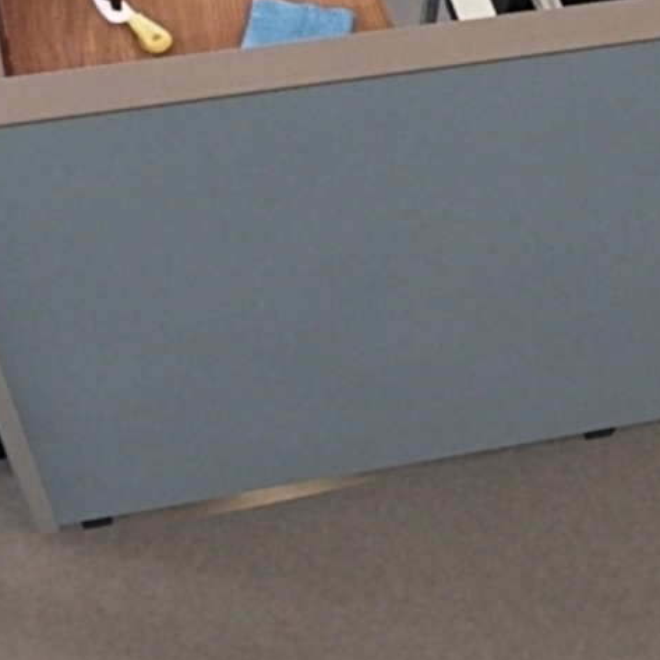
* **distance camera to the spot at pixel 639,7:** 1.07 m.
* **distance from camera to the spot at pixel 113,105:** 0.98 m.
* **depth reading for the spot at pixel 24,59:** 1.28 m.
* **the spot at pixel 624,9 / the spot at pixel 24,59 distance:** 0.59 m.
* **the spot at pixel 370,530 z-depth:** 1.71 m.
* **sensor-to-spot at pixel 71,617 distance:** 1.63 m.
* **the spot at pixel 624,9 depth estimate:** 1.07 m.
